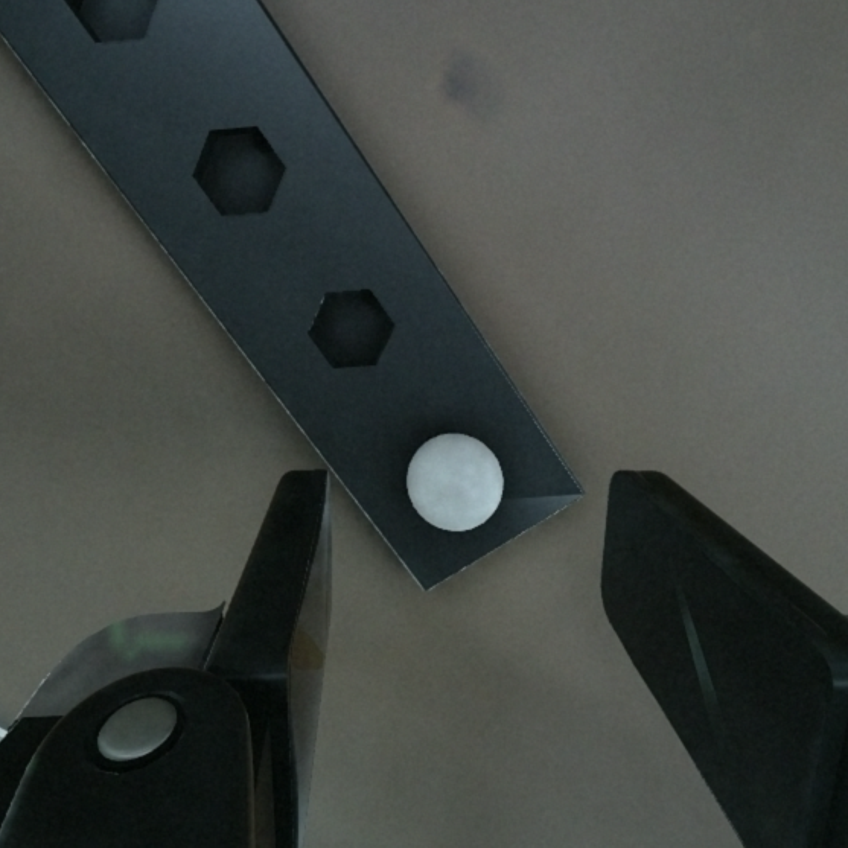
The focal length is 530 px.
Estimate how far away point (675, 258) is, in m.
0.119
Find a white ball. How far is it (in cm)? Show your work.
Pixel: (462, 466)
Edge pixels: (455, 433), (455, 530)
Apparent size = 530 − 433 = 97 px
Physical size ≈ 1.9 cm
Distance from the camera = focal length × physical size / apparent size = 530 × 1.9 / 97 = 10.4 cm
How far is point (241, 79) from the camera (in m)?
0.101
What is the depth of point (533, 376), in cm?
12.4
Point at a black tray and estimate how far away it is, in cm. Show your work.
Pixel: (367, 338)
Edge pixels: (185, 277), (358, 146)
Apparent size = √((358 − 185)² + (277 − 146)²) = 217 px
Physical size ≈ 4.4 cm
Distance from the camera = focal length × physical size / apparent size = 530 × 4.4 / 217 = 10.7 cm
